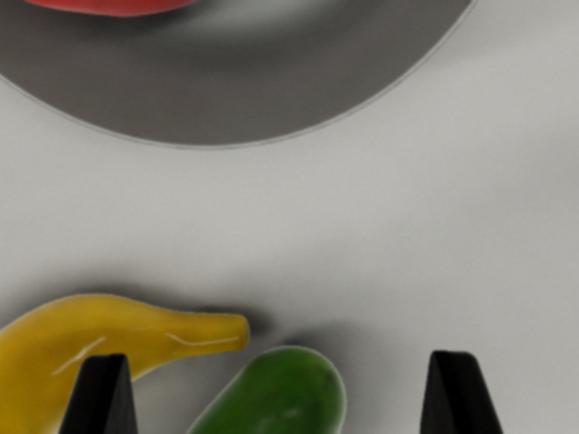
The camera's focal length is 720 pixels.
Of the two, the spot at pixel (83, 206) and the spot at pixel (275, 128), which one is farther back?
The spot at pixel (83, 206), I'd say.
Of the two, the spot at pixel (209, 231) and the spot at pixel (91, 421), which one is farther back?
The spot at pixel (209, 231), I'd say.
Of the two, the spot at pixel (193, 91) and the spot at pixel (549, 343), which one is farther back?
The spot at pixel (549, 343), I'd say.
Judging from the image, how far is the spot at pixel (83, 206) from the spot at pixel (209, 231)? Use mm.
I get 36 millimetres.
